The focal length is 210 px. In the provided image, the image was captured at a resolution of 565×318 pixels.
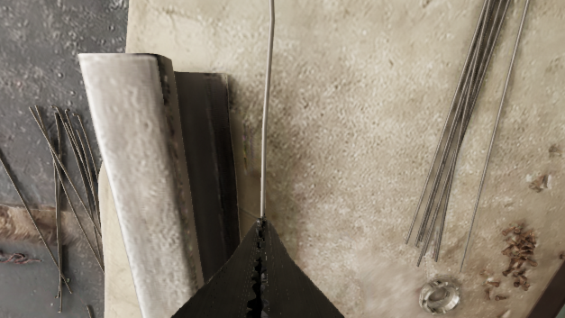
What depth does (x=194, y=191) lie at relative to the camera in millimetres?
153

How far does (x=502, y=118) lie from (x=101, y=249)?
0.48 metres

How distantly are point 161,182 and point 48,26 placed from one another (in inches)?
10.65

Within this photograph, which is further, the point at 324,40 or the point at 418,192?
the point at 418,192

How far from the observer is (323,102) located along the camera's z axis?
0.508ft

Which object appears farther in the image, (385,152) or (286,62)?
(385,152)

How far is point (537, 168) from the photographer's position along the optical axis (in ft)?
0.58

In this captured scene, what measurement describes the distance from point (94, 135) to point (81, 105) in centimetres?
3.6

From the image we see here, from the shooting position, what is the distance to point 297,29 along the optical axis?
142mm

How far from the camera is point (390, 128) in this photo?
162 mm

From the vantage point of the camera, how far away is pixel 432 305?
0.669 feet

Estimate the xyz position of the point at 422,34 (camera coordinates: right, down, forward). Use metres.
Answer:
(0.097, -0.086, 0.146)

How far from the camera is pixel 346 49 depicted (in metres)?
0.15

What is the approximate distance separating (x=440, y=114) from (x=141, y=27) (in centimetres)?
21.9

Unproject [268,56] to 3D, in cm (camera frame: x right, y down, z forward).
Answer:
(-0.5, -3.9, 8.1)

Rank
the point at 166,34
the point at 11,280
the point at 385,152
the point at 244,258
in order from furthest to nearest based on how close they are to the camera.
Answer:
the point at 11,280 → the point at 385,152 → the point at 166,34 → the point at 244,258

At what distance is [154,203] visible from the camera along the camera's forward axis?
10.8 centimetres

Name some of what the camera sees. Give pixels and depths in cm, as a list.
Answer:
- straight spoke [439,239]: 18.3 cm
- grey metal bar [181,196]: 11.1 cm
- silver ring [432,307]: 20.4 cm
- single grey metal spoke [270,52]: 8.1 cm
